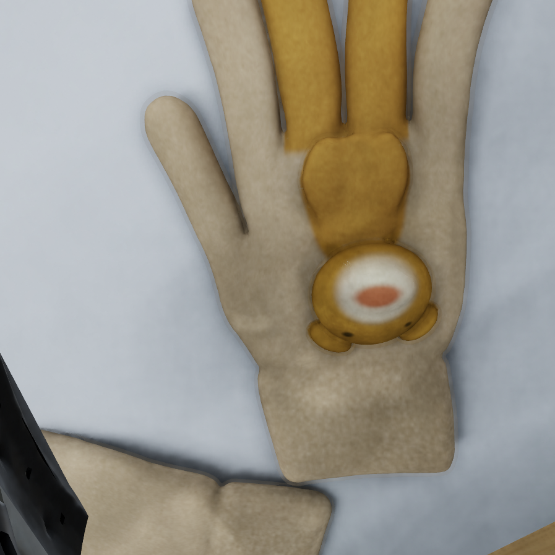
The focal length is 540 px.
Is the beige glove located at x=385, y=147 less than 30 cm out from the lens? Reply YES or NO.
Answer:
YES
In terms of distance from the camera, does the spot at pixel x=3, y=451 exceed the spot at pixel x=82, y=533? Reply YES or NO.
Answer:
NO
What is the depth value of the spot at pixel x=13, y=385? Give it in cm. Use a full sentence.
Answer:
The camera sees the spot at pixel x=13, y=385 at a depth of 10.7 cm.
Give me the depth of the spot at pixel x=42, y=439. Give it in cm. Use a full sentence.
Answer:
The distance from the camera to the spot at pixel x=42, y=439 is 11.7 cm.
